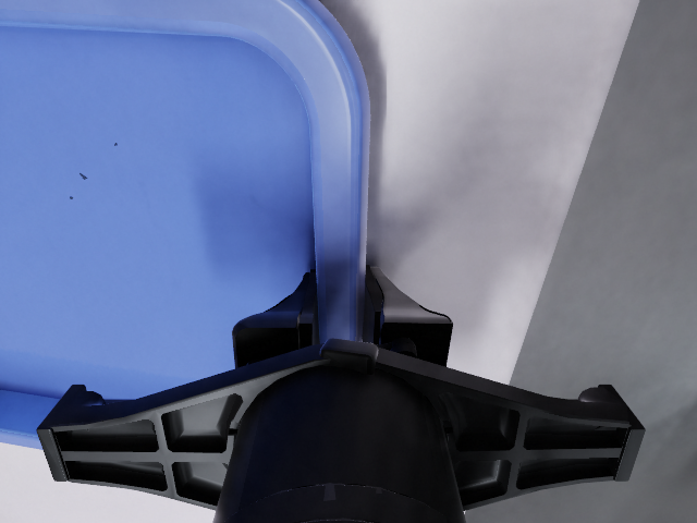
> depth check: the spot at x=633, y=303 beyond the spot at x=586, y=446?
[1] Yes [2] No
1
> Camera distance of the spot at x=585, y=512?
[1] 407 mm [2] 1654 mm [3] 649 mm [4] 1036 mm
2
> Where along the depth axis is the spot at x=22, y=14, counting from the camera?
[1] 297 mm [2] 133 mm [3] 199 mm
2
